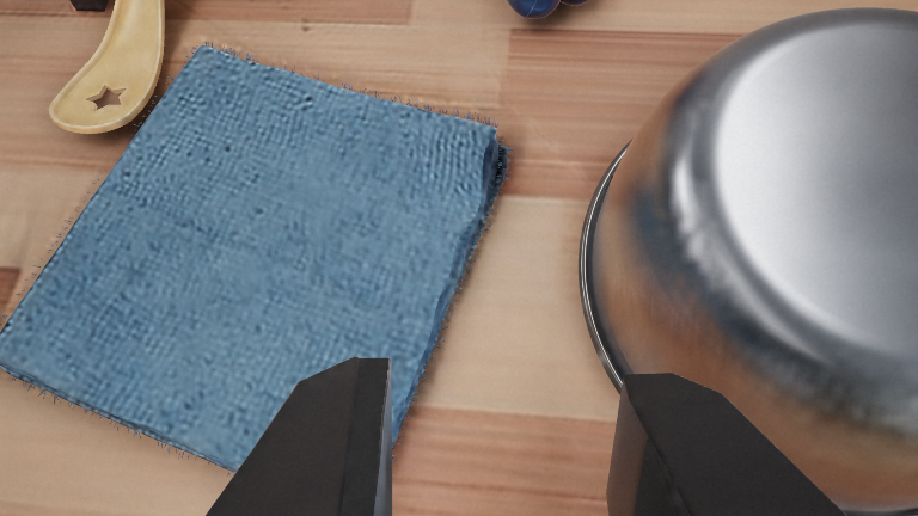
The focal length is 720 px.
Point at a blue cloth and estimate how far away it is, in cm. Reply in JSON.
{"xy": [175, 251], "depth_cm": 18.8}
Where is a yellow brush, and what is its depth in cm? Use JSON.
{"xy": [132, 24], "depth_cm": 22.8}
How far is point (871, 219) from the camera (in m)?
0.132
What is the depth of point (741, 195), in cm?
13.6
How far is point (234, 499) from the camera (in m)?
0.066
